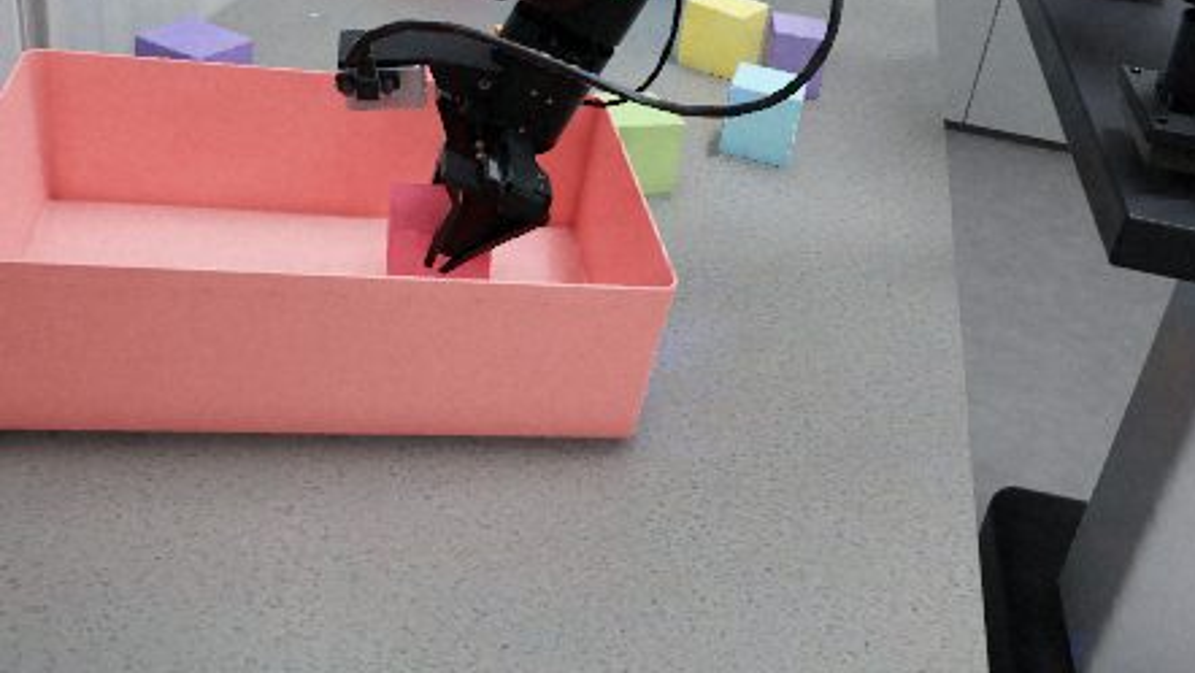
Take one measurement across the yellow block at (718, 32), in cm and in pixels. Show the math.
Real size ≈ 7.0 cm
Endpoints: (684, 24), (759, 43)
Size in the image = sqrt((759 - 684)^2 + (43 - 24)^2) = 77 px
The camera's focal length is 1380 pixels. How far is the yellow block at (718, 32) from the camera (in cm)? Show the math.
Distance = focal length * real size / size in the image = 1380 * 7.0 / 77 = 125.5 cm
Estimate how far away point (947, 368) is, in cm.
85.6
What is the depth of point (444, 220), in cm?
72.5
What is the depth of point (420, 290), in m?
0.648
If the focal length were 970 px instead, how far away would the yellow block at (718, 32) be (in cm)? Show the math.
Distance = focal length * real size / size in the image = 970 * 7.0 / 77 = 88.2 cm
